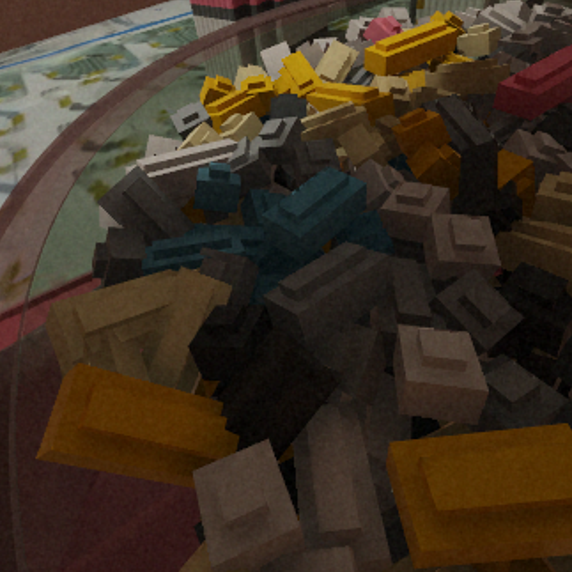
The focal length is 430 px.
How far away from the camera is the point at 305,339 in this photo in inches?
1.81

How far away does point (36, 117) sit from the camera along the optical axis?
204mm

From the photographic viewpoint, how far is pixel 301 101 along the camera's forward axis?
0.242ft

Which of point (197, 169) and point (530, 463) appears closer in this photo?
point (530, 463)

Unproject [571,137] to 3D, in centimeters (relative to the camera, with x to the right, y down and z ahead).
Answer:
(4.0, -2.2, 6.2)

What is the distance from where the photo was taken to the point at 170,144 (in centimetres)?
7.2

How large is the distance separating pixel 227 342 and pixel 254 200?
0.089 feet

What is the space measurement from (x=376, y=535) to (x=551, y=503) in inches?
0.50

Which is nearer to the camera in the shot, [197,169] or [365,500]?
[365,500]

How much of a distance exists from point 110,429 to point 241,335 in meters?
0.015

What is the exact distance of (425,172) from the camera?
0.063m

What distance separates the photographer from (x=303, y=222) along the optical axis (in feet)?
0.175

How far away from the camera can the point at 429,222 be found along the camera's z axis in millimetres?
55

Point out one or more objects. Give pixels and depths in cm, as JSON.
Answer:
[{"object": "loose tiny toy brick", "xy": [548, 498], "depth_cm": 3.4}]

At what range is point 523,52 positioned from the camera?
85 millimetres

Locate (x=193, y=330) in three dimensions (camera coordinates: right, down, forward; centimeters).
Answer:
(-1.0, 0.4, 4.8)
